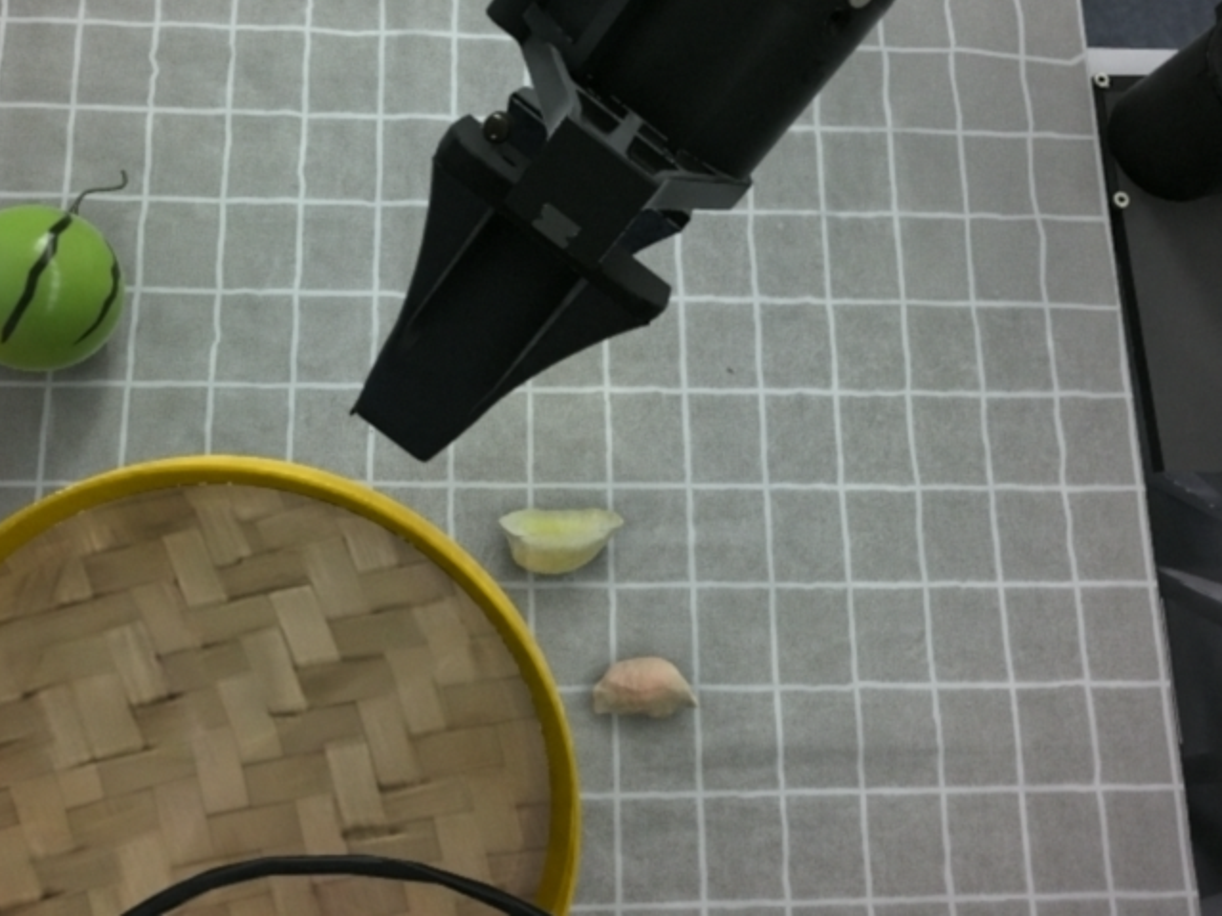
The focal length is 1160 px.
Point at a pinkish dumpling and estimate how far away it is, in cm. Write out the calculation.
Position in the image: (647, 693)
Endpoints: (594, 687), (689, 687)
Span in pixels = 689 - 594 = 95 px
Actual span ≈ 4.3 cm
Distance = focal length * actual span / span in pixels = 1160 * 4.3 / 95 = 52.5 cm
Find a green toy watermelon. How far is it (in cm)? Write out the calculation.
Position in the image: (46, 308)
Endpoints: (25, 205), (77, 363)
Span in pixels = sqrt((77 - 25)^2 + (363 - 205)^2) = 166 px
Actual span ≈ 7.3 cm
Distance = focal length * actual span / span in pixels = 1160 * 7.3 / 166 = 51.0 cm
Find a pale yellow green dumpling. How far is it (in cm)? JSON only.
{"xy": [532, 530], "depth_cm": 53.1}
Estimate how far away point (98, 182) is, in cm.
57.6
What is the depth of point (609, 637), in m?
0.548
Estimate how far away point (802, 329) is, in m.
0.589
